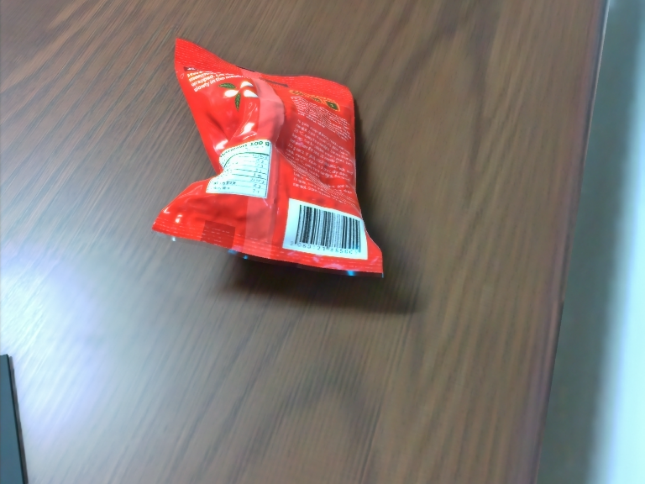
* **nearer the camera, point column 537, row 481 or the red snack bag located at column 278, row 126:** red snack bag located at column 278, row 126
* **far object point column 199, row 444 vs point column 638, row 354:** point column 638, row 354
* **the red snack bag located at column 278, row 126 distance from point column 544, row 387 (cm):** 18.8
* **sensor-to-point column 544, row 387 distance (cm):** 32.7
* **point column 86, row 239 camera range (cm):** 34.4
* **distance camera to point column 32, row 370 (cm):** 30.7
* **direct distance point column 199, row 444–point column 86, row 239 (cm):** 12.6
